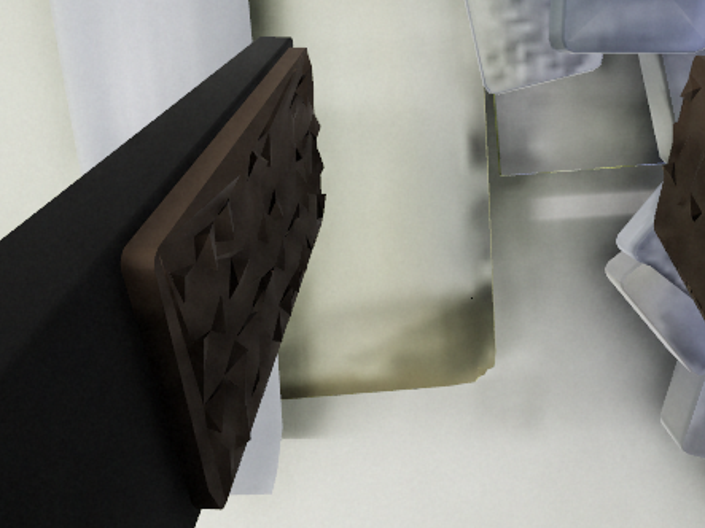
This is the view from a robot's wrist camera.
The depth at the spot at (681, 29) is 9.9 centimeters.
The distance from the camera to the spot at (451, 32) is 12.3 centimeters.
Comparing the spot at (334, 3) and the spot at (594, 484), the more distant object is the spot at (594, 484).
Comparing the spot at (358, 481) with the spot at (67, 135), the object at greater depth is the spot at (358, 481).
In this image, the depth of the spot at (619, 126) is roughly 13.5 centimeters.
The actual distance between the spot at (358, 481) and the spot at (681, 29) is close to 13.9 centimeters.
The spot at (594, 484) and the spot at (619, 126) sit about 9.7 centimeters from each other.
